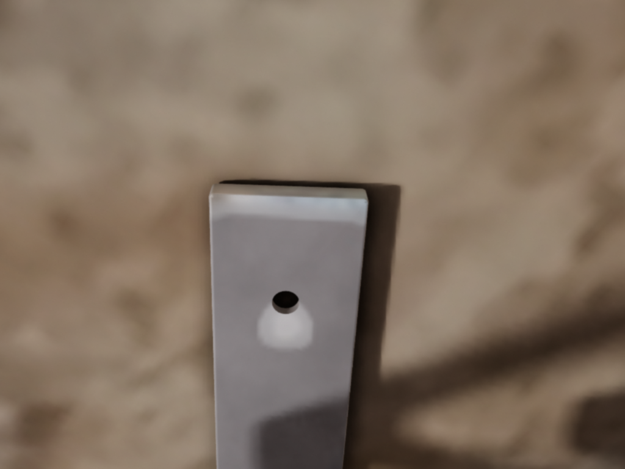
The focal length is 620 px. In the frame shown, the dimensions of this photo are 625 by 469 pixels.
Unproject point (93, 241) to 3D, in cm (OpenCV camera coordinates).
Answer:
(-3.3, 0.1, 9.4)

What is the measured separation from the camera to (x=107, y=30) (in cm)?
8.0

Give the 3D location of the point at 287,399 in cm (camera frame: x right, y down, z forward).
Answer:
(-0.4, 2.8, 10.3)

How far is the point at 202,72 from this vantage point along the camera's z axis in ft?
0.273

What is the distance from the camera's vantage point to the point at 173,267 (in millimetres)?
97

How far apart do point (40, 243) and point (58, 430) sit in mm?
38

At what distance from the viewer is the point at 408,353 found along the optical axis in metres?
0.105

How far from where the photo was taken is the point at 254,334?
0.318ft

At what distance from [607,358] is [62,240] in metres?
0.092

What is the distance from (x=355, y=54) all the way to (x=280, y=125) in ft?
0.046

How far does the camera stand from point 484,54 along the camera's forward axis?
83 millimetres

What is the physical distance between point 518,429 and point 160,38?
0.091 m

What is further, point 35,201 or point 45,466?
point 45,466

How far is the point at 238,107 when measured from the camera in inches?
3.37

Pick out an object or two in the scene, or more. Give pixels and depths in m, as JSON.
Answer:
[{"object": "silver perforated strip", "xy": [266, 414], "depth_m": 0.104}]

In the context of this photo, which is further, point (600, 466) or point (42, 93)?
point (600, 466)

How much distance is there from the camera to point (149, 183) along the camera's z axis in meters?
0.090
